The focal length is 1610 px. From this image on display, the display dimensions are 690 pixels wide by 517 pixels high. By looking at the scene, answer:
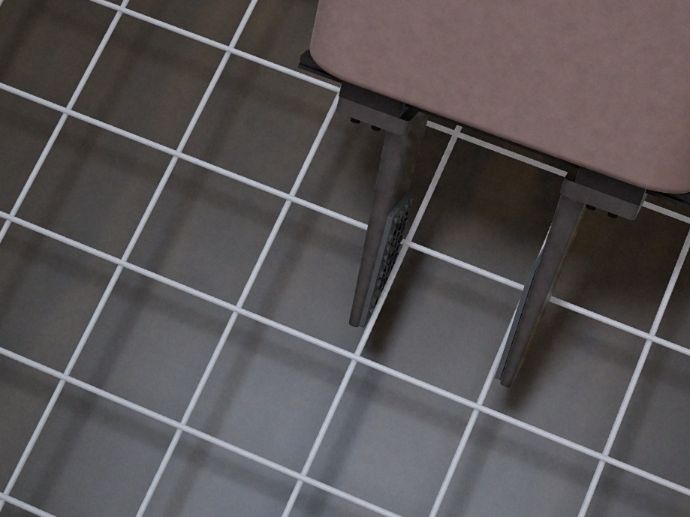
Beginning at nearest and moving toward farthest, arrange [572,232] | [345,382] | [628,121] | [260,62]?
[628,121], [572,232], [345,382], [260,62]

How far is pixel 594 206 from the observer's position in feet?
1.816

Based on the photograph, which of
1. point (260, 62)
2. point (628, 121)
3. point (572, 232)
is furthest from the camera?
point (260, 62)

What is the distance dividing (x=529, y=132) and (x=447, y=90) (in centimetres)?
3.2

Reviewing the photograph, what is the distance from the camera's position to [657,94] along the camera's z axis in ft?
1.714

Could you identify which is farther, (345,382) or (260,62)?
(260,62)

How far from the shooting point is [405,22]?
1.782 ft

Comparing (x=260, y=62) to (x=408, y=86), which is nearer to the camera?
(x=408, y=86)

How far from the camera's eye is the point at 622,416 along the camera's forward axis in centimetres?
59.6

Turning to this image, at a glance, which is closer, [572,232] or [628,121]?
[628,121]

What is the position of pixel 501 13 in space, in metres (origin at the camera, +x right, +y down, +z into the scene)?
(0.051, -0.081, 0.530)

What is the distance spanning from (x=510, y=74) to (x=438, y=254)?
4.05 inches

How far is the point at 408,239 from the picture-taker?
62.4cm

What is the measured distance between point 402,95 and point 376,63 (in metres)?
0.014

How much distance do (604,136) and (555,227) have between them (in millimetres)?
46

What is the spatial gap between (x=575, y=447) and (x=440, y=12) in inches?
6.68

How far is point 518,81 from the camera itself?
0.538 meters

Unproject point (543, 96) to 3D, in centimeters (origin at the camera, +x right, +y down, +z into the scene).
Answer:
(6.6, -5.4, 53.7)

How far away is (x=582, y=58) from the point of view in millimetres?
526

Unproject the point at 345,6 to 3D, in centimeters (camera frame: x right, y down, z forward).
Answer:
(0.0, -8.6, 55.0)

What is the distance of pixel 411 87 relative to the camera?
0.553 m

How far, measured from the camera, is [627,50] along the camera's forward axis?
20.47 inches

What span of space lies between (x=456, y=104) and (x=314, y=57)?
0.055 meters
